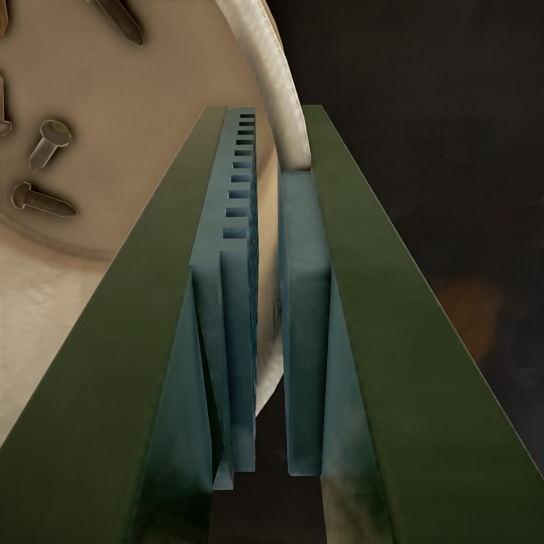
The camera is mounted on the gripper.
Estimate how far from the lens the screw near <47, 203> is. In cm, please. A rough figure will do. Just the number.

14

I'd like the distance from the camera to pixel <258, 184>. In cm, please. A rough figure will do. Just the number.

14

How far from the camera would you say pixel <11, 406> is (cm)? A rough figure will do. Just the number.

11

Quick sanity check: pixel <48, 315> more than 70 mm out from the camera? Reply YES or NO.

YES.

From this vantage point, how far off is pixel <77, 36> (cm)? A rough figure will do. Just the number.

12

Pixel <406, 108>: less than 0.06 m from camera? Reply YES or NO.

NO.

